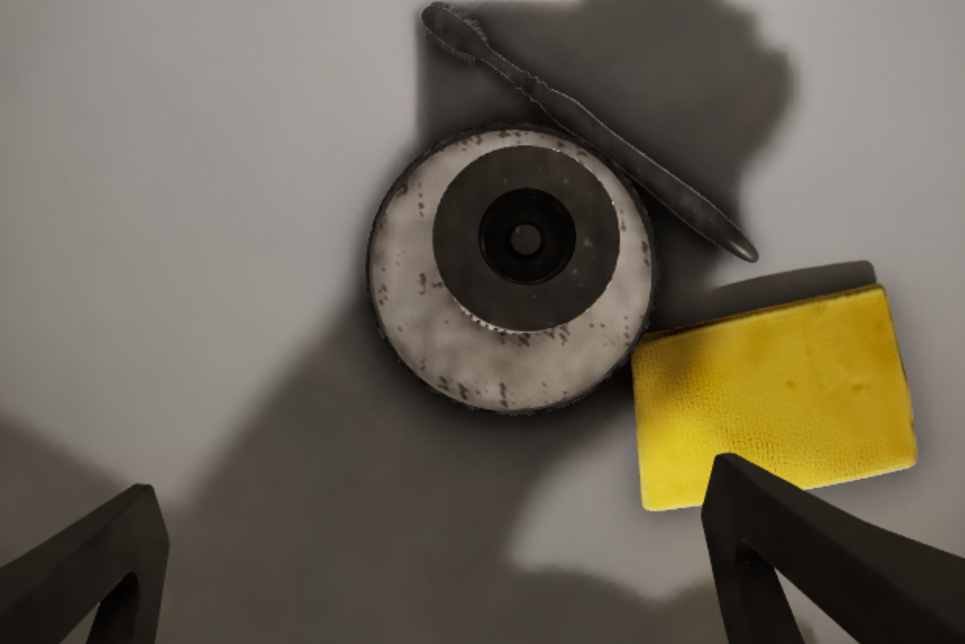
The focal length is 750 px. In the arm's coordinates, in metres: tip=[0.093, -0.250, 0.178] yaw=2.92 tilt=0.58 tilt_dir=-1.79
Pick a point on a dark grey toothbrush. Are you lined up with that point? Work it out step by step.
Dark grey toothbrush: at (680, 199)
Going straight down, the gripper lands at: (429, 414)
Offset right in the image ≈ 0.114 m
Offset up in the image ≈ 0.090 m
Image right, in the arm's axes = (cos(yaw), sin(yaw)) = (cos(2.92), sin(2.92)) = (-0.976, 0.220)
Image up, in the arm's axes = (-sin(yaw), cos(yaw)) = (-0.220, -0.976)
Move = offset right · image right + offset up · image up = 0.114 · (-0.976, 0.220) + 0.090 · (-0.220, -0.976) = (-0.131, -0.063) m
Goal = tip + move = (0.093, -0.250) + (-0.131, -0.063) = (-0.038, -0.313) m
Distance to move = √((-0.131)² + (-0.063)²) = 0.145 m
Lined up (within 0.02 m)? 0.145 ≥ 0.02, so no
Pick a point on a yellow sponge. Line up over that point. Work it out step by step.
Yellow sponge: at (843, 385)
Going straight down, the gripper lands at: (429, 414)
Offset right in the image ≈ 0.166 m
Offset up in the image ≈ 0.005 m
Image right, in the arm's axes = (cos(yaw), sin(yaw)) = (cos(2.92), sin(2.92)) = (-0.976, 0.220)
Image up, in the arm's axes = (-sin(yaw), cos(yaw)) = (-0.220, -0.976)
Move = offset right · image right + offset up · image up = 0.166 · (-0.976, 0.220) + 0.005 · (-0.220, -0.976) = (-0.163, 0.032) m
Goal = tip + move = (0.093, -0.250) + (-0.163, 0.032) = (-0.070, -0.218) m
Distance to move = √((-0.163)² + 0.032²) = 0.166 m
Lined up to begin with (within 0.02 m)? 0.166 ≥ 0.02, so no
